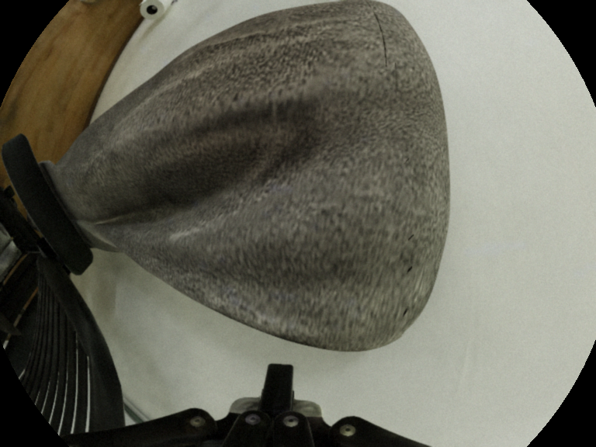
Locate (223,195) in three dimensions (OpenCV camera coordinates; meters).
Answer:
(-0.039, -0.015, 0.112)

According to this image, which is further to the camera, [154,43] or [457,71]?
[154,43]

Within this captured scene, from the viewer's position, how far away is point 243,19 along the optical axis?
26.5 centimetres

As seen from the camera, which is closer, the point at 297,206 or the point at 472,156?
the point at 297,206

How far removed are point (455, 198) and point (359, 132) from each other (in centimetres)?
12.3

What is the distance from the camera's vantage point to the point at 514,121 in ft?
0.40

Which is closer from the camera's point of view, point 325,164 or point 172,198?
point 325,164

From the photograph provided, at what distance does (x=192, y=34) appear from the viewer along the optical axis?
1.051 feet

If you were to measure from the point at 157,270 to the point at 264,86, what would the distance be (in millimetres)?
124

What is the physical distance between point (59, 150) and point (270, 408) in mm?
1157

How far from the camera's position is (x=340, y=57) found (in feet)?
0.24

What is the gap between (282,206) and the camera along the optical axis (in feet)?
0.30

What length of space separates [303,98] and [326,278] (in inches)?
2.92

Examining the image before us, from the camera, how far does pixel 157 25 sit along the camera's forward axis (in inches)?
18.20

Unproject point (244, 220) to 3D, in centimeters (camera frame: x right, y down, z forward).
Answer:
(-2.4, -0.2, 9.6)

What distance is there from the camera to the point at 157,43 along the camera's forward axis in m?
0.40

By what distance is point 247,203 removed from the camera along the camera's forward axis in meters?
0.10
